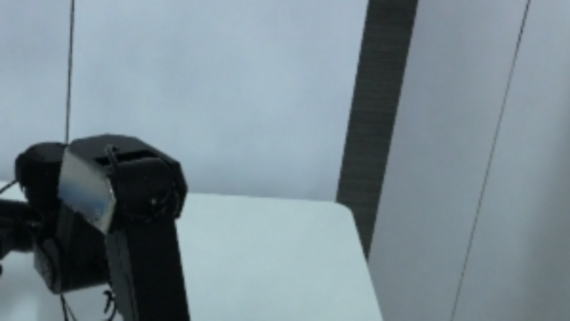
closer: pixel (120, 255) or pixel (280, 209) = pixel (120, 255)
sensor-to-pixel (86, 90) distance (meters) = 1.57
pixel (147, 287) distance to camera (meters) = 1.03
